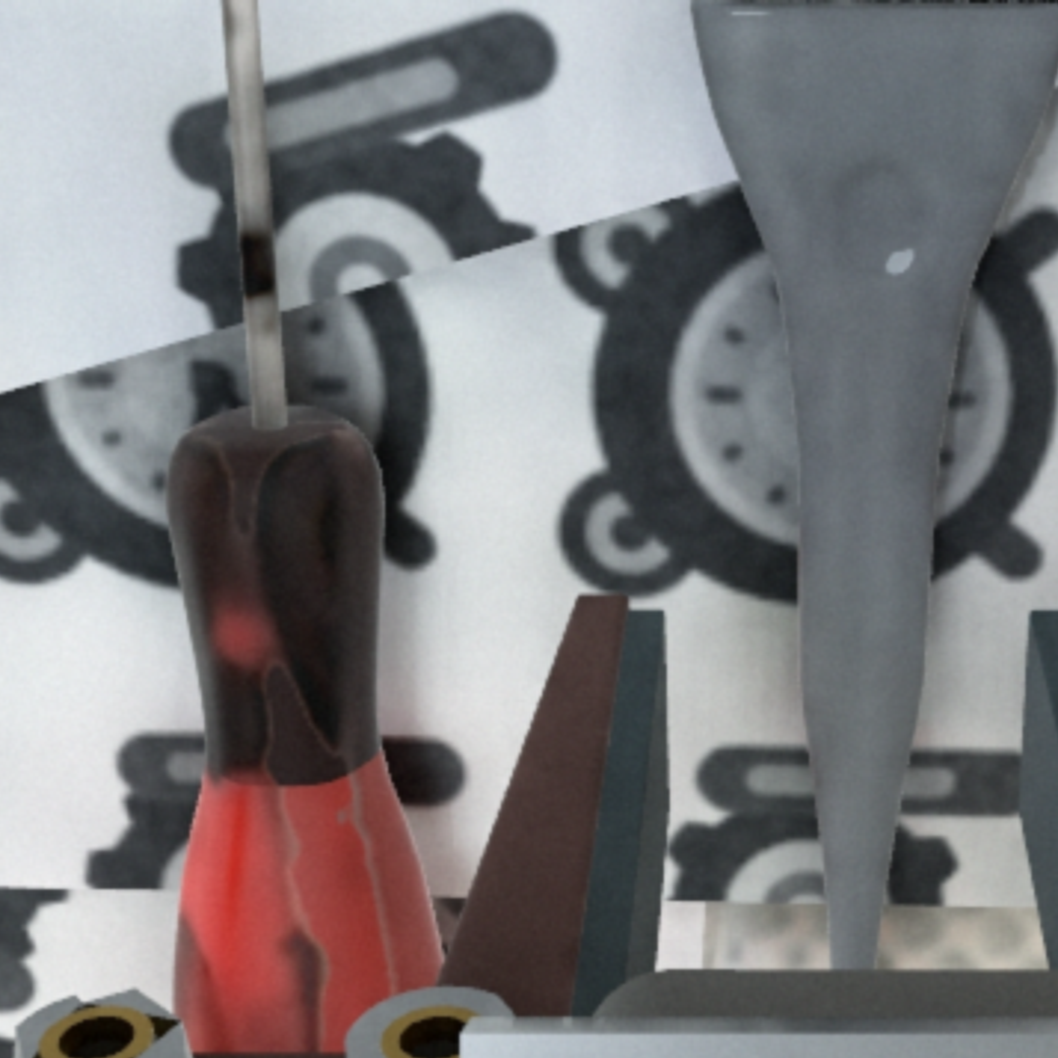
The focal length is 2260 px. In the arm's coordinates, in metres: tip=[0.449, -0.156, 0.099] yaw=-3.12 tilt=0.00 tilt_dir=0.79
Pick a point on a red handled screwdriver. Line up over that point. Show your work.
Red handled screwdriver: pixel (306, 766)
Where the gripper would land: (838, 568)
Offset right in the image ≈ -0.049 m
Offset up in the image ≈ -0.016 m
Image right, in the arm's axes = (cos(yaw), sin(yaw)) = (cos(-3.12), sin(-3.12)) = (-1.000, -0.022)
Image up, in the arm's axes = (-sin(yaw), cos(yaw)) = (0.022, -1.000)
Move = offset right × image right + offset up × image up = -0.049 × (-1.000, -0.022) + (-0.016) × (0.022, -1.000) = (0.049, 0.017) m
Target = tip + move = (0.449, -0.156) + (0.049, 0.017) = (0.498, -0.139) m
Distance to move = √(0.049² + 0.017²) = 0.052 m
Already lined up (within 0.02 m)? 0.052 ≥ 0.02, so no
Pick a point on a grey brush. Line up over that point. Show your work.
Grey brush: pixel (869, 205)
Where the gripper would land: (838, 568)
Offset right in the image ≈ 0.003 m
Offset up in the image ≈ 0.036 m
Image right, in the arm's axes = (cos(yaw), sin(yaw)) = (cos(-3.12), sin(-3.12)) = (-1.000, -0.022)
Image up, in the arm's axes = (-sin(yaw), cos(yaw)) = (0.022, -1.000)
Move = offset right × image right + offset up × image up = 0.003 × (-1.000, -0.022) + 0.036 × (0.022, -1.000) = (-0.002, -0.036) m
Target = tip + move = (0.449, -0.156) + (-0.002, -0.036) = (0.447, -0.192) m
Distance to move = √((-0.002)² + (-0.036)²) = 0.036 m
Already lined up (within 0.02 m)? 0.036 ≥ 0.02, so no
